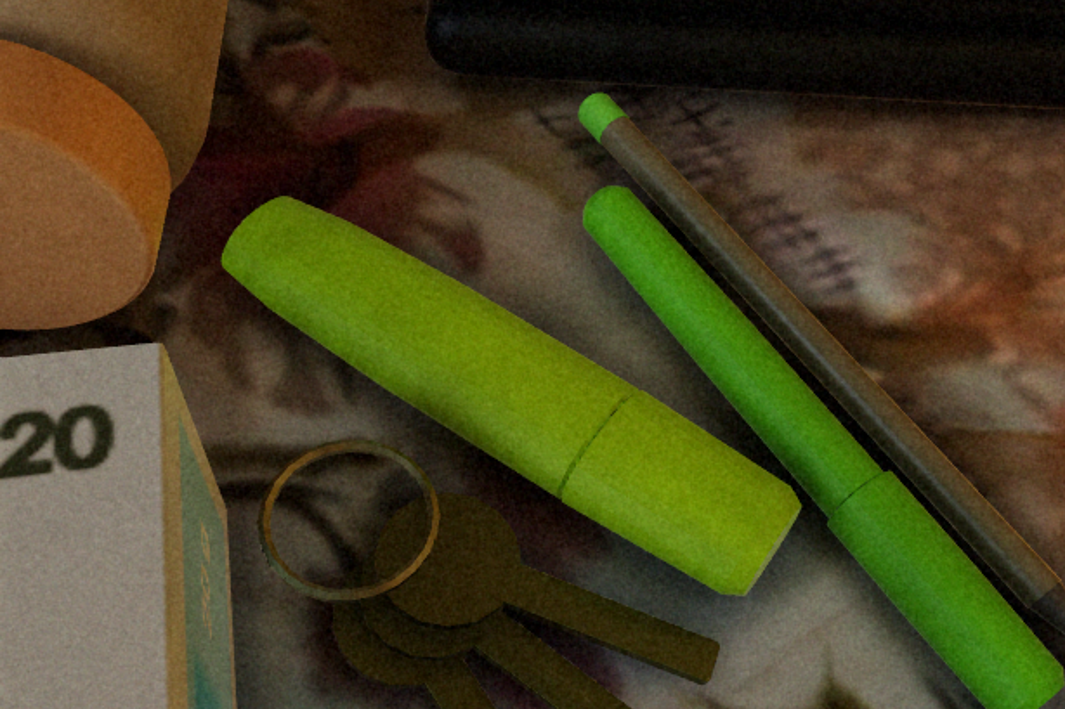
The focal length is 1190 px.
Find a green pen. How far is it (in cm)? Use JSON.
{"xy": [692, 305], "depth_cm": 20.7}
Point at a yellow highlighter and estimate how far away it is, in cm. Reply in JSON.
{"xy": [490, 347], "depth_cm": 19.2}
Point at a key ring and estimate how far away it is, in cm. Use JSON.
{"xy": [425, 626], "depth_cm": 17.7}
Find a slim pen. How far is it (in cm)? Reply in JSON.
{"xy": [824, 357], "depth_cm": 21.1}
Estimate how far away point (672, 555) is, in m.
0.182
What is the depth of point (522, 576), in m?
0.183
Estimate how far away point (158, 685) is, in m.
0.125
